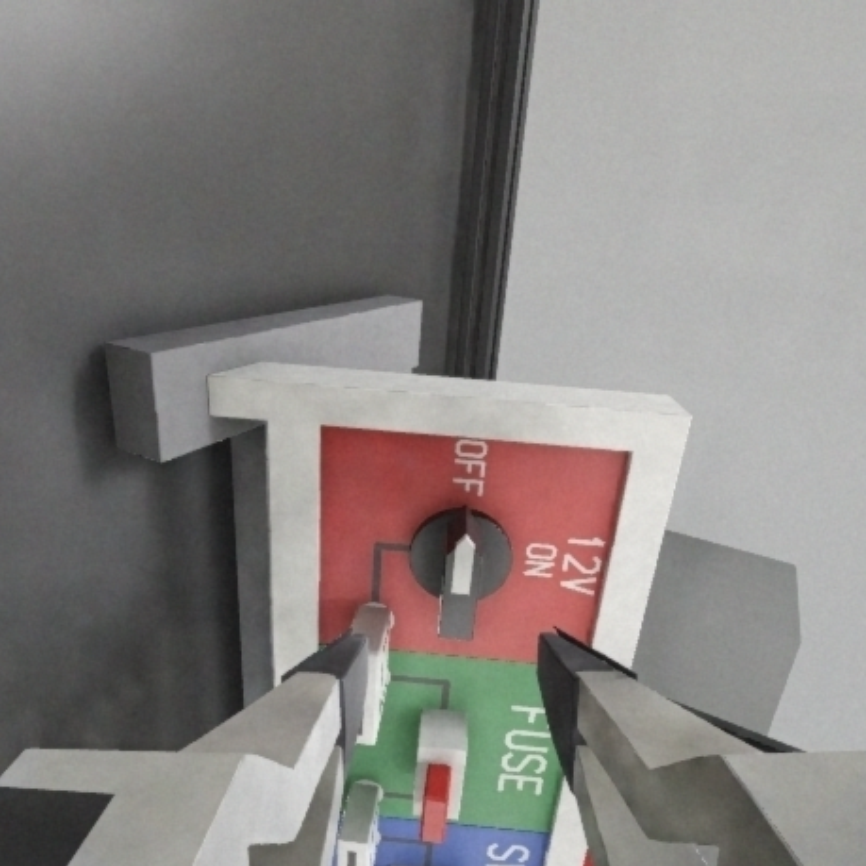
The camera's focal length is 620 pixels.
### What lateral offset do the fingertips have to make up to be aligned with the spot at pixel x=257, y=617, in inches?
3 inches to the left to line up with the spot at pixel x=257, y=617.

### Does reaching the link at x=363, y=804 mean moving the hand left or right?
Looks like left.

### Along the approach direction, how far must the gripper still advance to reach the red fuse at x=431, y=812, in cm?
4 centimeters forward.

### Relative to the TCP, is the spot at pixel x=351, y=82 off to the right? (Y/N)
N

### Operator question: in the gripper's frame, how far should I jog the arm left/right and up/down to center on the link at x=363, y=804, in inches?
Aligning the claw with the link at x=363, y=804 in the gripper's frame takes 1 inch to the left and 4 inches down.

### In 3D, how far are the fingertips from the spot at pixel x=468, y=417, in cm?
The gap is 7 centimeters.

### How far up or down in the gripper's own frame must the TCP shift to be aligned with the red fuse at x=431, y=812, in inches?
In the gripper frame, the vertical correction needed to align with the red fuse at x=431, y=812 is 3 inches down.

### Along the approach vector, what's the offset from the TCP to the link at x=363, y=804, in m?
Around 0.06 meters forward.

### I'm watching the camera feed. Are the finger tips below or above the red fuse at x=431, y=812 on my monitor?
In the shot, the finger tips are above the red fuse at x=431, y=812.

